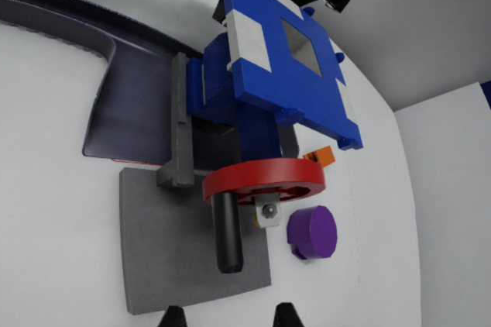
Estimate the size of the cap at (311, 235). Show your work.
True size ≈ 5.7 cm
Endpoints: (309, 206), (314, 258)
Size in pixels = √((314 - 309)² + (258 - 206)²) = 52 px
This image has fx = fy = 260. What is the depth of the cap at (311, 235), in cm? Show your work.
Distance from the camera = focal length × true size / size in pixels = 260 × 5.7 / 52 = 28.5 cm
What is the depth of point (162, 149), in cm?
19.9
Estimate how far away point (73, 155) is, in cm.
15.3
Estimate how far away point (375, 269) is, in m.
0.437
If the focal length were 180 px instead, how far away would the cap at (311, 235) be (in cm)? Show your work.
Distance from the camera = focal length × true size / size in pixels = 180 × 5.7 / 52 = 19.7 cm
